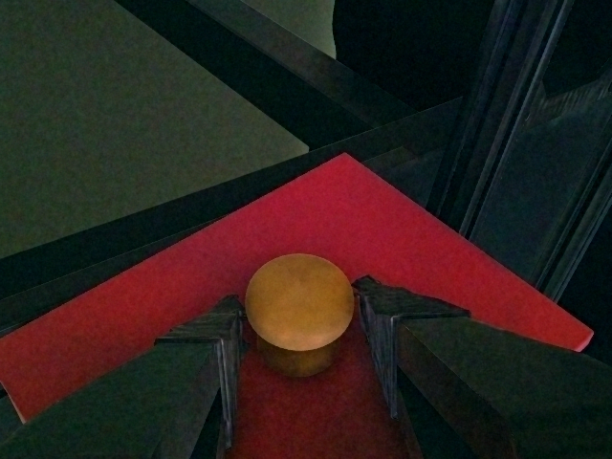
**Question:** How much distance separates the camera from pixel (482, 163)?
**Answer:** approximately 27.1 cm

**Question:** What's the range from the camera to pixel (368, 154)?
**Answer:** approximately 26.9 cm

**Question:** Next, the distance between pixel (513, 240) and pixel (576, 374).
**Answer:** approximately 33.4 cm

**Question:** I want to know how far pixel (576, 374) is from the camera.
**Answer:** approximately 9.0 cm

